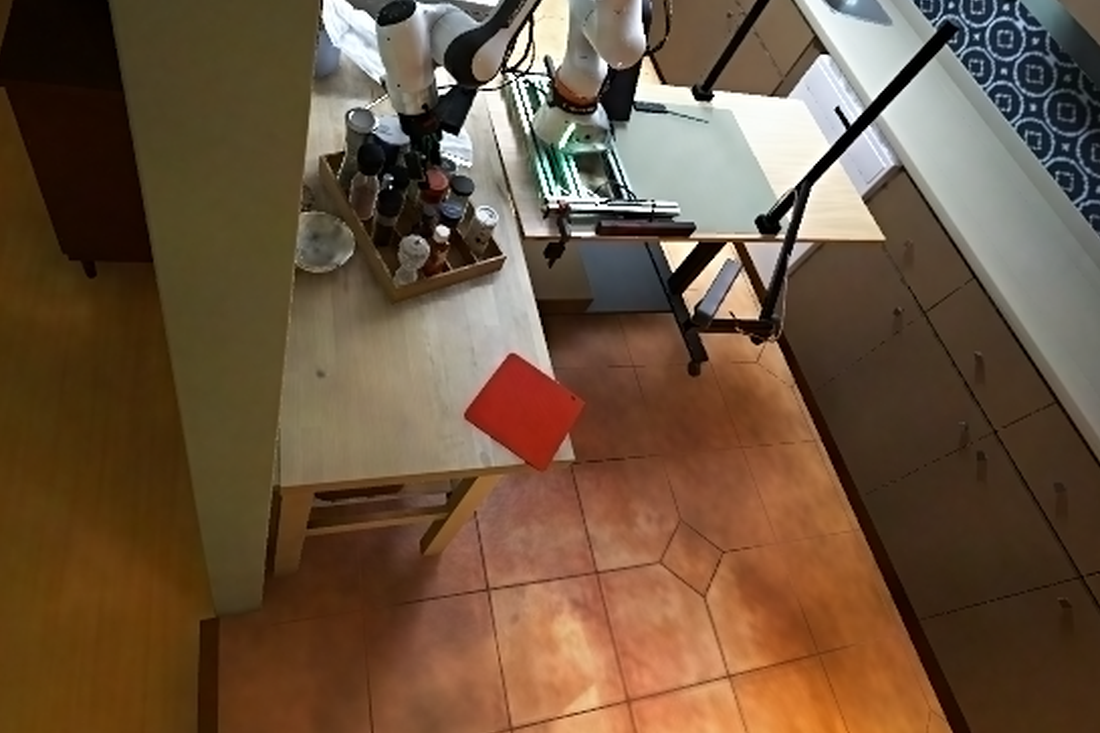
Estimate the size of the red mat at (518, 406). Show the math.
Real size ≈ 18.5 cm
Opposite edges: (486, 383), (564, 438)
Apparent size = √((564 − 486)² + (438 − 383)²) = 95 px
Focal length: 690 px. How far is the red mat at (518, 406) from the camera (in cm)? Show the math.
Distance from the camera = focal length × real size / apparent size = 690 × 18.5 / 95 = 134.4 cm
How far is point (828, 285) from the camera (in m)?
2.688
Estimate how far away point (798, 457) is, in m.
2.697
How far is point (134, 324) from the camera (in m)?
2.112
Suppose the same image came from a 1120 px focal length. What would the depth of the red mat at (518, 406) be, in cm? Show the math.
Distance from the camera = focal length × real size / apparent size = 1120 × 18.5 / 95 = 218.1 cm
